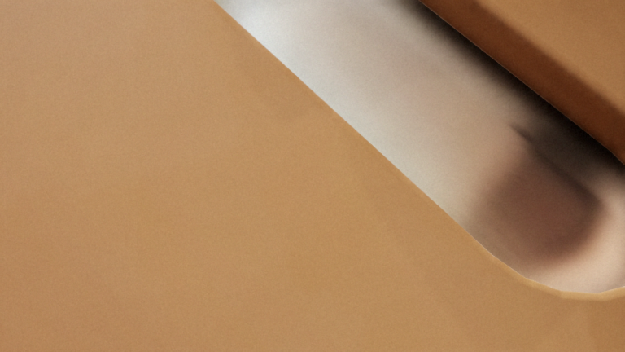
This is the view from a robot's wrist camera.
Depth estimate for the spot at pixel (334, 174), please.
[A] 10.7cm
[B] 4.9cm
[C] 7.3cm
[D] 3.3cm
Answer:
[C]
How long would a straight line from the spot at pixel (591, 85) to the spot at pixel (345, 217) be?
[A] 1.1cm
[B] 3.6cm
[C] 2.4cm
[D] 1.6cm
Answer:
[B]
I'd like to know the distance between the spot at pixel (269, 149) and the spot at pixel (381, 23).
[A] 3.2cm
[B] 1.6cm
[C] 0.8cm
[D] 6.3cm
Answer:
[A]
